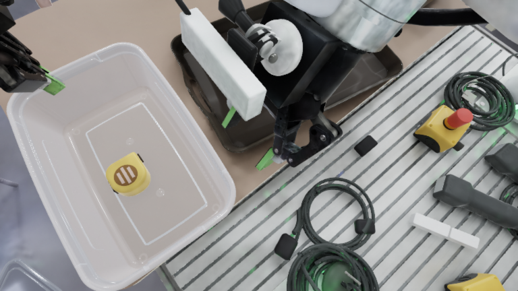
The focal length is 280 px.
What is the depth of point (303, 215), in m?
0.572
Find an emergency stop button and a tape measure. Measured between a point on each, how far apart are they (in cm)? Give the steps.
Emergency stop button: pixel (450, 124), depth ~ 59.5 cm
Tape measure: pixel (132, 176), depth ~ 43.1 cm
Gap in the image plane ~ 61.8 cm
Depth gap = 59.5 - 43.1 = 16.4 cm
Straight-line distance = sqrt(gap in the image plane**2 + depth gap**2) = sqrt(61.8**2 + 16.4**2) = 63.9 cm
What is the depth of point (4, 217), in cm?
128.0
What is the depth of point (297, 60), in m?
0.186
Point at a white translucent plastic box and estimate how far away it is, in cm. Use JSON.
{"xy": [59, 139], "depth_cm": 46.2}
